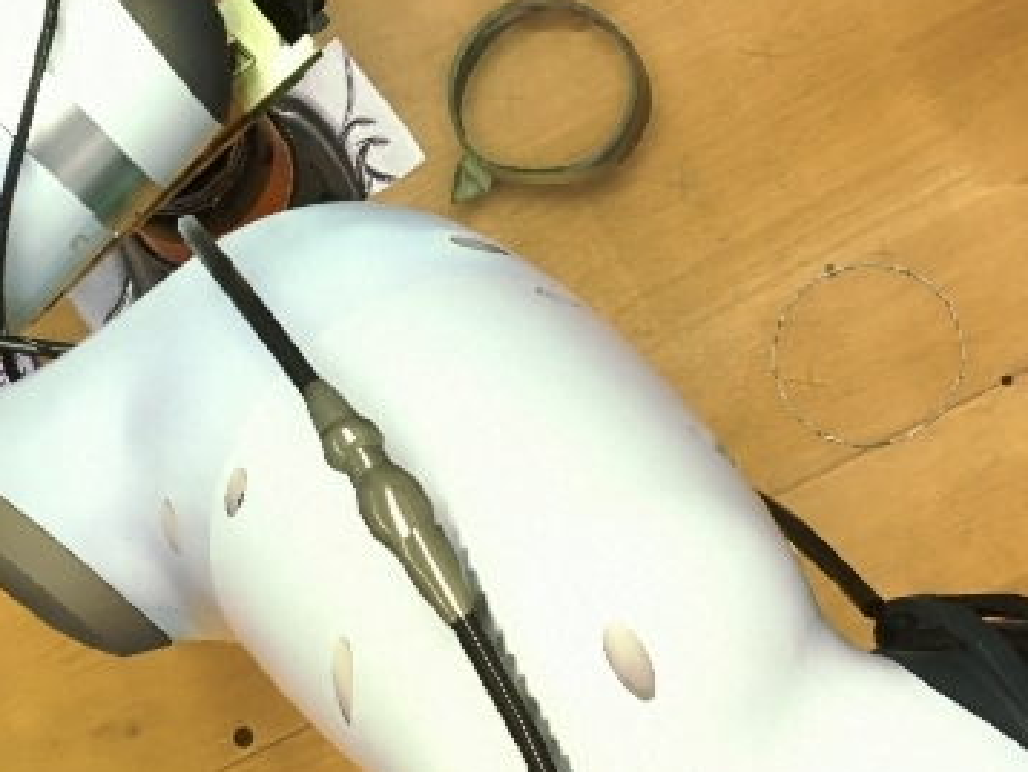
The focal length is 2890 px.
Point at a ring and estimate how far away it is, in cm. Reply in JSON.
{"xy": [615, 156], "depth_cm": 123.9}
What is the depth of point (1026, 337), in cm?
120.7
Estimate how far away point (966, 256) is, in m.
1.217
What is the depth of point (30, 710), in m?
1.273
